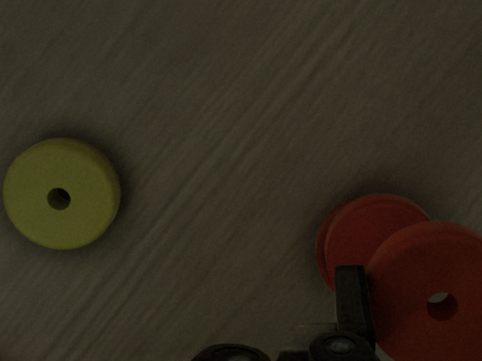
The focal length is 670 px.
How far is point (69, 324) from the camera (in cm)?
23.7
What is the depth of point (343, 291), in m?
0.149
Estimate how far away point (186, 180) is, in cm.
22.6
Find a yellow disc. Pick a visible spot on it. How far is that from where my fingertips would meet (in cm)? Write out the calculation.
Where the fingertips would meet: pixel (433, 300), depth ≈ 16.8 cm
Yellow disc: pixel (24, 181), depth ≈ 21.4 cm
Forward = object depth − fingertip depth = 21.4 − 16.8 = 4.6 cm
Right of the fingertips ≈ -12.2 cm
Down from the fingertips ≈ -2.7 cm
Distance = √(forward² + right² + down²) = √(4.6² + (-12.2)² + (-2.7)²) = 13.3 cm
